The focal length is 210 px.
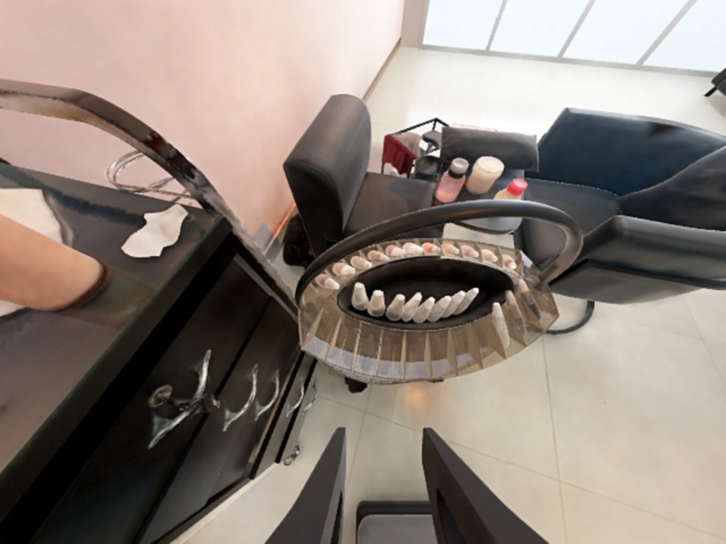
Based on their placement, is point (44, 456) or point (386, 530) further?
point (386, 530)

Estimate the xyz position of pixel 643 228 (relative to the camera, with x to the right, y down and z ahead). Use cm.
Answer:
(66.0, -10.3, 49.4)

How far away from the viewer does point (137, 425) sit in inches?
9.12

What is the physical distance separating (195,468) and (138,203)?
399 millimetres

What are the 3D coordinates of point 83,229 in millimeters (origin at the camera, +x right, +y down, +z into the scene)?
(-326, -50, 245)

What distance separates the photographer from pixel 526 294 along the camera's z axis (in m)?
0.349

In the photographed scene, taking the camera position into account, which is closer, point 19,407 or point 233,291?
point 19,407

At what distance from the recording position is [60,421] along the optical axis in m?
0.160

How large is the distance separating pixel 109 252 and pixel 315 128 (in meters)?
0.659

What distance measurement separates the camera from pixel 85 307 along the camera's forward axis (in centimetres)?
19.6

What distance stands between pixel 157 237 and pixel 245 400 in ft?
1.151

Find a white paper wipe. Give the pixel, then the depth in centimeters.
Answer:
(155, 234), 22.7 centimeters

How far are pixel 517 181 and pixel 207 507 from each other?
99.7 cm

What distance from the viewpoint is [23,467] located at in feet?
0.484

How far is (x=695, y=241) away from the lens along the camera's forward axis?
1.551ft

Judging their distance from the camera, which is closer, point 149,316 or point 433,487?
point 433,487

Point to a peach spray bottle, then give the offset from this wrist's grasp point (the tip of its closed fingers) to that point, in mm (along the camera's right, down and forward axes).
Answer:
(65, 272), offset (-266, -61, 106)

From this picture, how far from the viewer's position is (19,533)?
0.161m

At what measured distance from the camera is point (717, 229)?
0.576m
